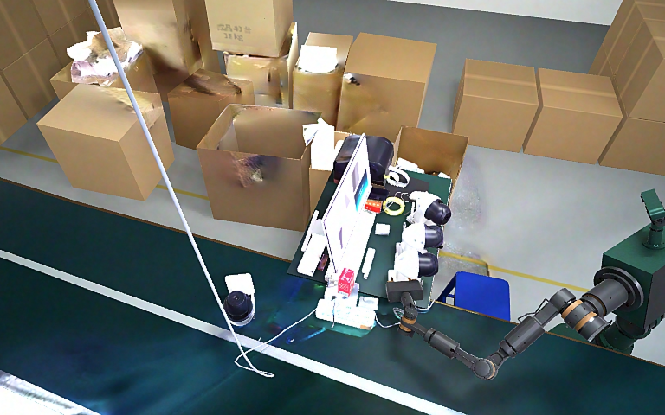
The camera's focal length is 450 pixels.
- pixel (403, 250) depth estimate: 2.01 m
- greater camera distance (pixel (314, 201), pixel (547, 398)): pixel (314, 201)
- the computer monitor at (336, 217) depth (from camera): 1.78 m
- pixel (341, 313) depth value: 1.86 m
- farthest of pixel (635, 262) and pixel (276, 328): pixel (276, 328)
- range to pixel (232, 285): 1.89 m
